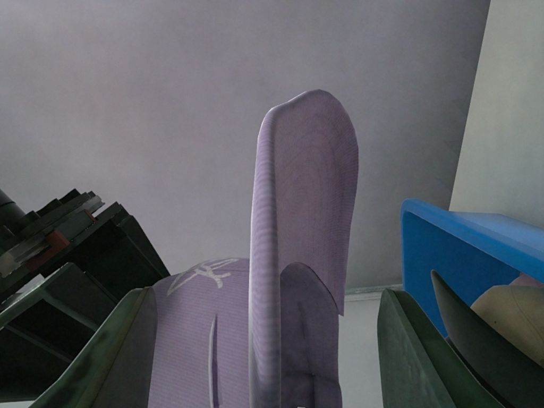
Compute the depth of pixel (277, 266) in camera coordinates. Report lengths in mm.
79 mm.
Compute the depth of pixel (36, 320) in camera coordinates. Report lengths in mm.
153 mm.
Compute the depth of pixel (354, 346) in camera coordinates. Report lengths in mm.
789 mm.
